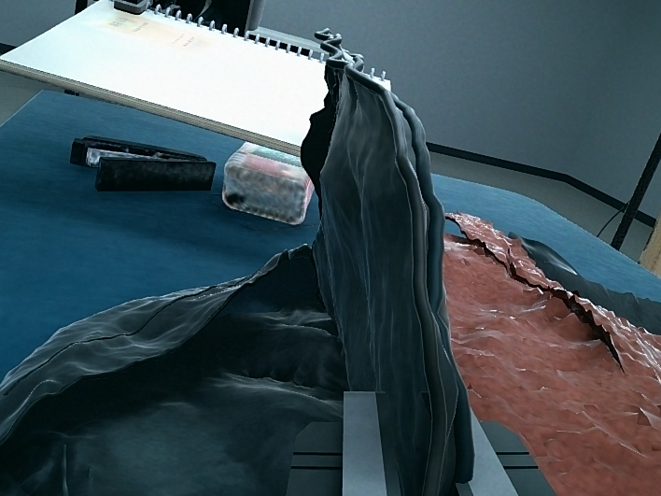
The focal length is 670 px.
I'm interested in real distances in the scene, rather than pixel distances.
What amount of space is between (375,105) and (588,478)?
4.47 inches

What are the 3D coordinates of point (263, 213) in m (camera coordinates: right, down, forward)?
(-0.058, -0.030, 0.581)

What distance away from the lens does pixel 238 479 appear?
0.768 ft

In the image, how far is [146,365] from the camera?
309 mm

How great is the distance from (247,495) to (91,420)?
67 mm

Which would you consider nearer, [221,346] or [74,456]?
[74,456]

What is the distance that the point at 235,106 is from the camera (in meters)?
0.447

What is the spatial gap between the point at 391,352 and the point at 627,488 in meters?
0.090

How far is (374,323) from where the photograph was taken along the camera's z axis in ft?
0.491

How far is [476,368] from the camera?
0.220 metres

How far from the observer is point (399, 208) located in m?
0.129

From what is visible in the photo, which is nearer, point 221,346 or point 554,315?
point 554,315

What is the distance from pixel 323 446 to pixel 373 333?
2.24 inches

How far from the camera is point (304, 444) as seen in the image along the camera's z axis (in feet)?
0.316

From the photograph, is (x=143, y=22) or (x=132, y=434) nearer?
(x=132, y=434)

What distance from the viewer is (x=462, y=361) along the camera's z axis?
22.6cm

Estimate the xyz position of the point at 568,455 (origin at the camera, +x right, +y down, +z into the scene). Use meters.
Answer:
(0.066, 0.058, 0.185)
